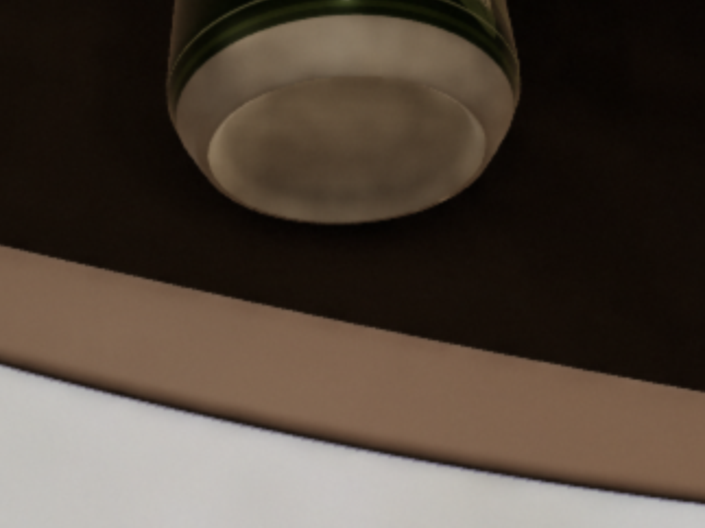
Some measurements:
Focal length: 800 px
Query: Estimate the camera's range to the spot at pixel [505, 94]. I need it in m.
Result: Roughly 0.135 m from the viewpoint.
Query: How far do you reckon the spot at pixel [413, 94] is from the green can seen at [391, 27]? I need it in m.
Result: That's roughly 0.023 m.
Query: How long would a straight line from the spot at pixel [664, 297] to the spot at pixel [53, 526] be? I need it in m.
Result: Around 0.157 m.
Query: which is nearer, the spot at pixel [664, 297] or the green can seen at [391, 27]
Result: The green can seen at [391, 27], it seems.
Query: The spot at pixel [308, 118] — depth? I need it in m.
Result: 0.147 m.
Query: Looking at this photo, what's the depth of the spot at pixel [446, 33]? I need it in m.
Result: Close to 0.121 m.
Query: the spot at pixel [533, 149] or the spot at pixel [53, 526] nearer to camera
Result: The closer one is the spot at pixel [53, 526].
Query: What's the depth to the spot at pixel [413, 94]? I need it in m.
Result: The camera is 0.140 m from the spot at pixel [413, 94].
